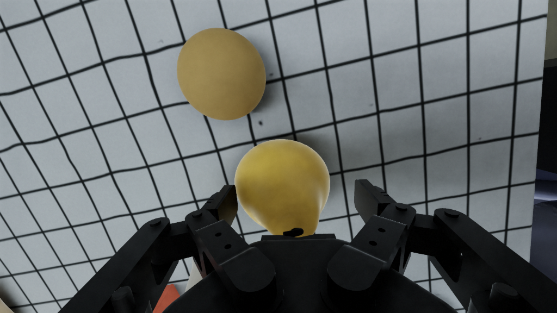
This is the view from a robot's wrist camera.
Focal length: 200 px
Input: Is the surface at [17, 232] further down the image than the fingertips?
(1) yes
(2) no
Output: (1)
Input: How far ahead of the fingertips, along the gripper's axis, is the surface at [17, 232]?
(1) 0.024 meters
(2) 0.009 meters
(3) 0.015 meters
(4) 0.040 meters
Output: (4)
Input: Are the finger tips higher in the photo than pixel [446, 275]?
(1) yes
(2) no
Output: (1)
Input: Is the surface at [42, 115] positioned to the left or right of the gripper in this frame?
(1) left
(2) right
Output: (1)
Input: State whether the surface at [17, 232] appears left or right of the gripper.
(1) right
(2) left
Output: (2)
